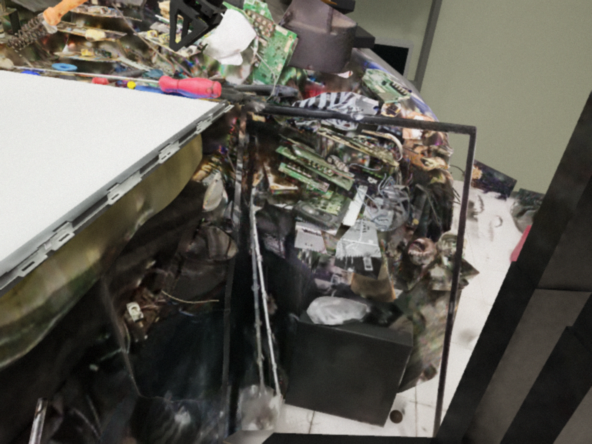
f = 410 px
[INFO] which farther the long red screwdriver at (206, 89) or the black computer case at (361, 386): The black computer case
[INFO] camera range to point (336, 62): 101.8 centimetres
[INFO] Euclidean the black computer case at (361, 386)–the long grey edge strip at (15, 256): 106.5 centimetres
